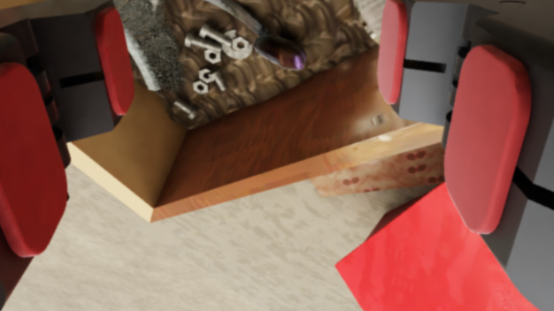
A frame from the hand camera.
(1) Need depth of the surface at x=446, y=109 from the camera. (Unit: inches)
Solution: 5
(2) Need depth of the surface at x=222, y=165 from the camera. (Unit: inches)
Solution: 11
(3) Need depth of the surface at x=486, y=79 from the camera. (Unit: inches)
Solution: 3
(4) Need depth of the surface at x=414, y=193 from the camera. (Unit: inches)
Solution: 16
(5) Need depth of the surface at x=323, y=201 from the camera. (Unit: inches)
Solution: 17
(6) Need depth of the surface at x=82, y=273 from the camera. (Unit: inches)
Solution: 26
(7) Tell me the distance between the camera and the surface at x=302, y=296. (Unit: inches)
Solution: 24
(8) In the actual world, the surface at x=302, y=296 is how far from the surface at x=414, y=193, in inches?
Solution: 11
